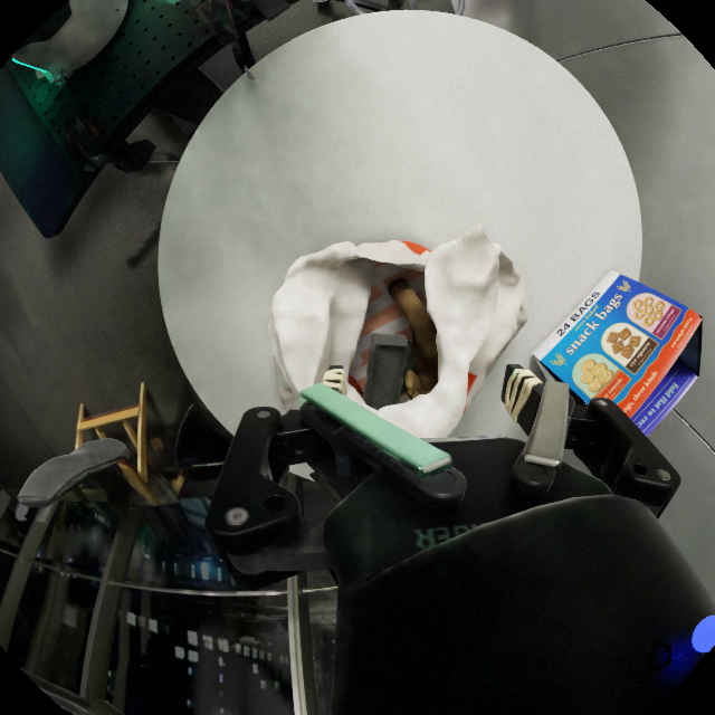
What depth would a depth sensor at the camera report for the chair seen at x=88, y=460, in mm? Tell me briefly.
Roughly 1127 mm from the viewpoint.
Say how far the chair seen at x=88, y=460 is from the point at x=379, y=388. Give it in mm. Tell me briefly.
Straight line: 1620 mm.
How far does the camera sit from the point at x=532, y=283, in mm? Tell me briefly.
That's 457 mm.
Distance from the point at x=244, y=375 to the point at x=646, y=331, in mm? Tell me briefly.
About 648 mm.
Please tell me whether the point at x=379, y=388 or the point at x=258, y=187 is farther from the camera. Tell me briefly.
The point at x=379, y=388 is further away.
